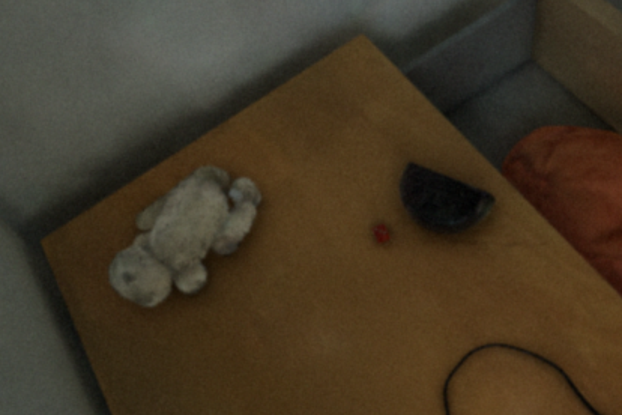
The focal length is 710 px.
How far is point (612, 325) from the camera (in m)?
0.677
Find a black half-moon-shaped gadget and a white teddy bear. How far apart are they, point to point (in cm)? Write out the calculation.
Black half-moon-shaped gadget: pixel (449, 206), depth ≈ 73.9 cm
White teddy bear: pixel (203, 196), depth ≈ 77.7 cm
Difference across the image ≈ 25.9 cm
Depth difference = 77.7 - 73.9 = 3.8 cm
Straight-line distance = √(difference across the image² + depth difference²) = √(25.9² + 3.8²) = 26.2 cm
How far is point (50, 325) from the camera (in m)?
0.839
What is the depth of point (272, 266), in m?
0.803
